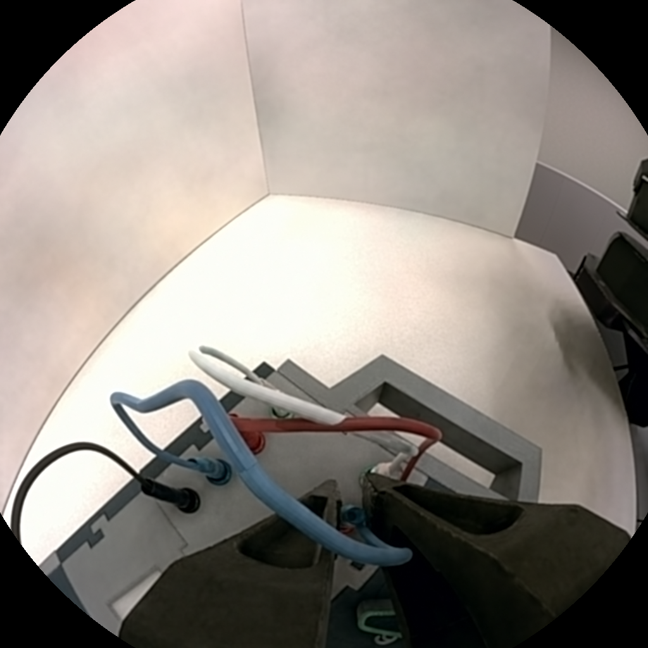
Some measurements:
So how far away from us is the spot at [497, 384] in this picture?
22.2 centimetres

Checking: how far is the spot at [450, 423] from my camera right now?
11.8 centimetres

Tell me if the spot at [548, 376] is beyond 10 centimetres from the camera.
Yes

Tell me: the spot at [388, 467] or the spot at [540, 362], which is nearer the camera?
The spot at [388, 467]

